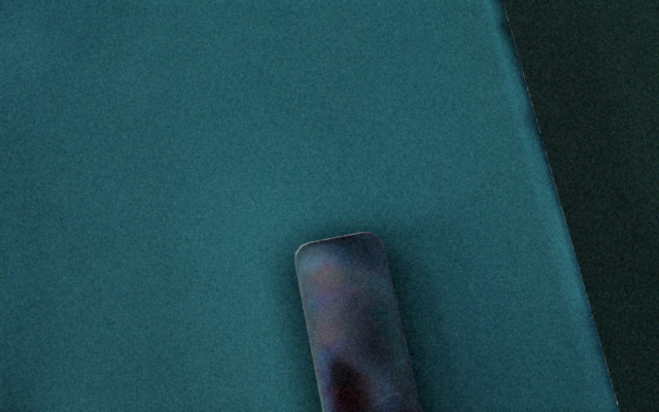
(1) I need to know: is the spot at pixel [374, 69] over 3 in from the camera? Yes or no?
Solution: Yes.
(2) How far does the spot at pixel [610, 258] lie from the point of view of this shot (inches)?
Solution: The camera is separated from the spot at pixel [610, 258] by 6.0 in.
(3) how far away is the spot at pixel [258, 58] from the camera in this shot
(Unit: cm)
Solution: The distance between the lens and the spot at pixel [258, 58] is 14.9 cm.
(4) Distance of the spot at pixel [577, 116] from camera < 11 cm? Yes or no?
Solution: No.
